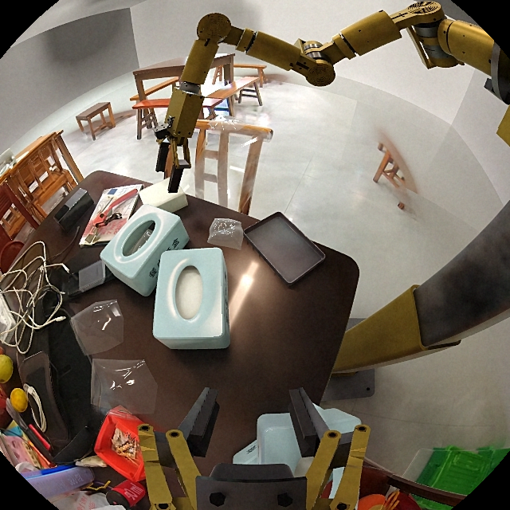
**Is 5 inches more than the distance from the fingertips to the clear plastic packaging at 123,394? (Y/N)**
N

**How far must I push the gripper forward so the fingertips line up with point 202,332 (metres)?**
0.119 metres

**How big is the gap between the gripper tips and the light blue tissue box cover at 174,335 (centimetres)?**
16.3 centimetres

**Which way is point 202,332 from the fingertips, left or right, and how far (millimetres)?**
left 72 millimetres

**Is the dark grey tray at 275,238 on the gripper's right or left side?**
right

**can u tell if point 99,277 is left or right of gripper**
left

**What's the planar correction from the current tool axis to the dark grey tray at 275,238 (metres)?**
right 0.045 metres, then up 0.198 metres

